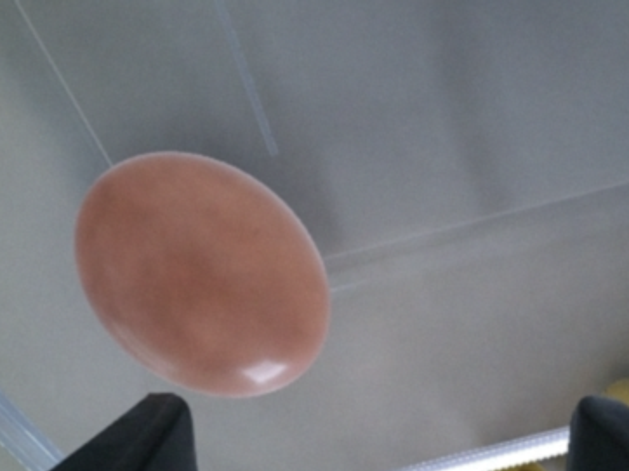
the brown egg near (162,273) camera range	0.118 metres
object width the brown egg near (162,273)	0.053 metres
